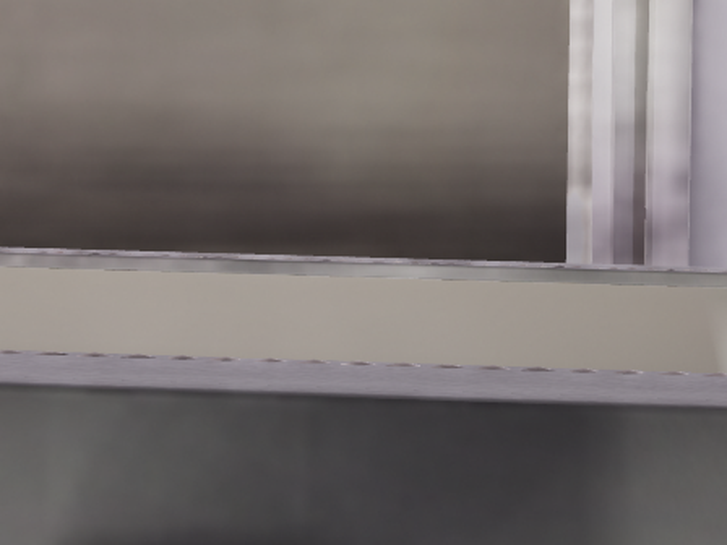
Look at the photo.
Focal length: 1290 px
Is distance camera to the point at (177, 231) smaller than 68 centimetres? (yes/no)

yes

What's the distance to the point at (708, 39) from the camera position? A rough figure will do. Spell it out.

forty-five centimetres

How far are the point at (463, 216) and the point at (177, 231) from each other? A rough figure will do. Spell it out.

nine centimetres

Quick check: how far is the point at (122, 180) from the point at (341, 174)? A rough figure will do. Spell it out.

seven centimetres

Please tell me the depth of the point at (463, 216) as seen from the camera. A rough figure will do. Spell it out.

forty-two centimetres

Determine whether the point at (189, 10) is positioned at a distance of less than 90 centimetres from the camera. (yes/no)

yes

